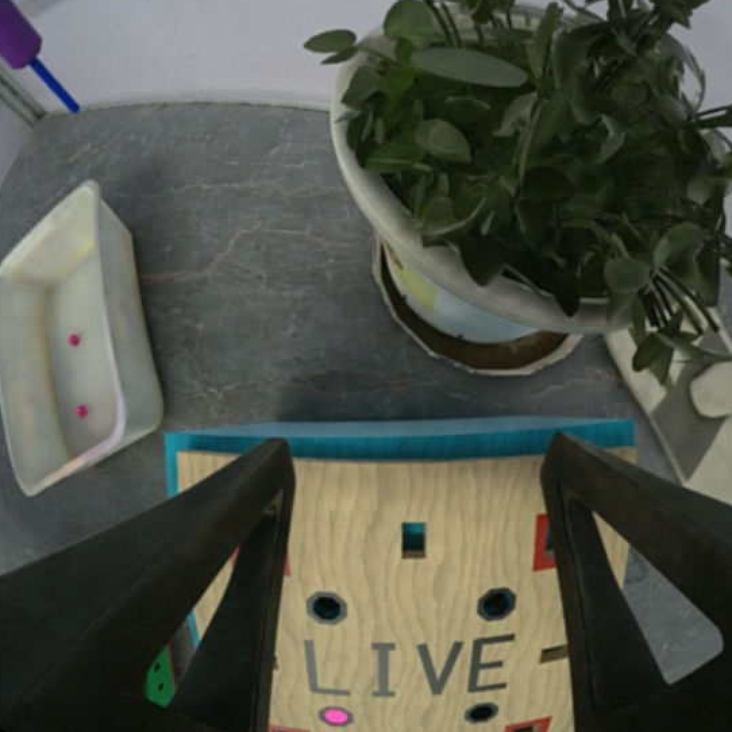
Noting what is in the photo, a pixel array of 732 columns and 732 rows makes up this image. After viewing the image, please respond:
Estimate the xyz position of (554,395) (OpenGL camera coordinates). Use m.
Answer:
(0.131, -0.021, -0.235)

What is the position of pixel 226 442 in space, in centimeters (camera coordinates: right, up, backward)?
(-4.6, -2.5, -11.4)

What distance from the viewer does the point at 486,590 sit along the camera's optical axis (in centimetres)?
9.7

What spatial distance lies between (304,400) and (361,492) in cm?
14.9

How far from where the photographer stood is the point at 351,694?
0.094 meters

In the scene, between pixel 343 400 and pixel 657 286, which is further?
pixel 343 400

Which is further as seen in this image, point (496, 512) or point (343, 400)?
point (343, 400)

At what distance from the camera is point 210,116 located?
11.13 inches

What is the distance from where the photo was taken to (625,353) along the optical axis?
0.218 metres

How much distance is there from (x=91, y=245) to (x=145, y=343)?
128 millimetres

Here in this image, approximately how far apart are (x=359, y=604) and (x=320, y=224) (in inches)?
9.55

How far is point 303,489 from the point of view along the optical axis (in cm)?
10.4

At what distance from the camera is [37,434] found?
220 millimetres

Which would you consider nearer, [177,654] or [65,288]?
[177,654]

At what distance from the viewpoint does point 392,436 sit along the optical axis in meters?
0.111

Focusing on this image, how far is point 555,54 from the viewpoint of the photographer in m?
0.059

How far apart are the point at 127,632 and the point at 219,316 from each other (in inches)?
10.12
